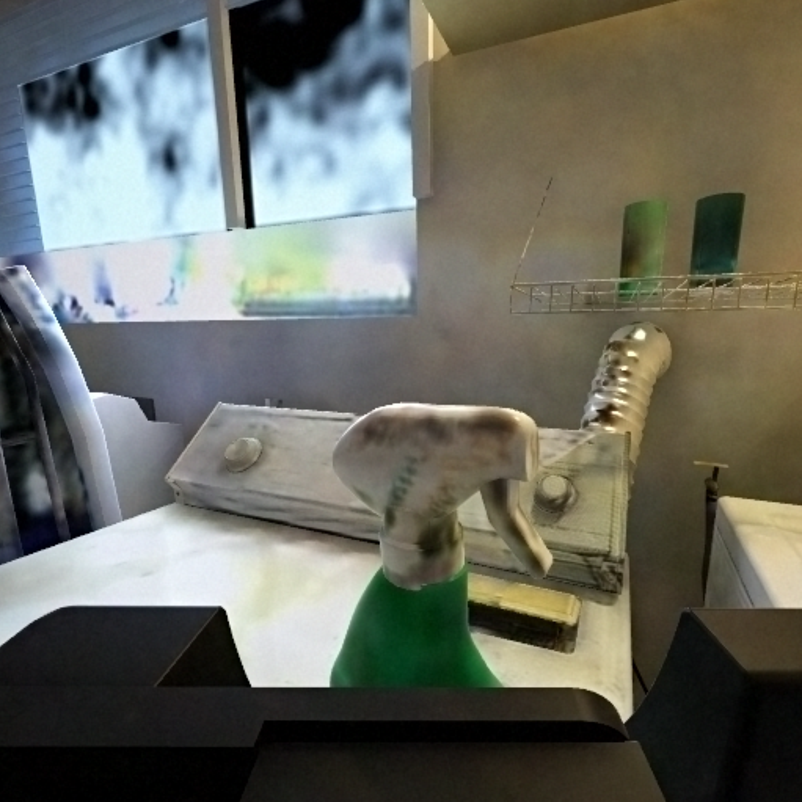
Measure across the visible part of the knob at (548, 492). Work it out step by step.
Physical span: about 4.8 cm
Edges: (534, 492), (574, 492)
Span in pixels = 574 - 534 = 40 px
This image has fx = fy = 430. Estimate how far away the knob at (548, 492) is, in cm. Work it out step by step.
Distance from the camera = focal length * physical span / span in pixels = 430 * 4.8 / 40 = 51.6 cm
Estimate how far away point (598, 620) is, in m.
0.438
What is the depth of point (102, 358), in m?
1.369
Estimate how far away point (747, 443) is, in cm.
76.9
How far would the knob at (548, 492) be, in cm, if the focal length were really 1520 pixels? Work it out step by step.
Distance from the camera = focal length * physical span / span in pixels = 1520 * 4.8 / 40 = 182.4 cm
